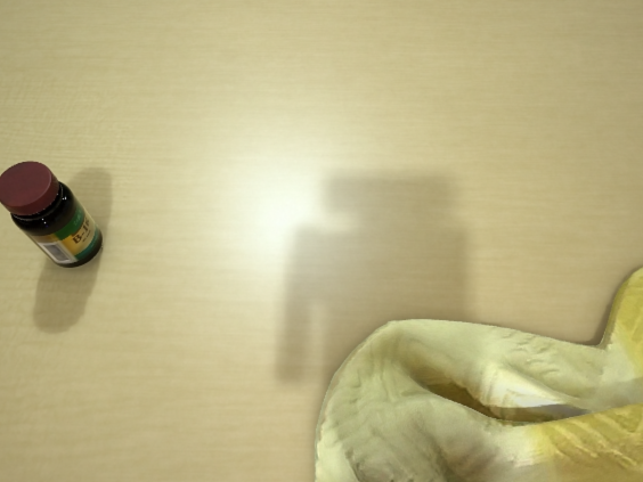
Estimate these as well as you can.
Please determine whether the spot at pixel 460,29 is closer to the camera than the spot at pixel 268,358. no
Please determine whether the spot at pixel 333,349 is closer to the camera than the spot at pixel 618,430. no
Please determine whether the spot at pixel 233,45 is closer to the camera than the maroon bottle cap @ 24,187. no
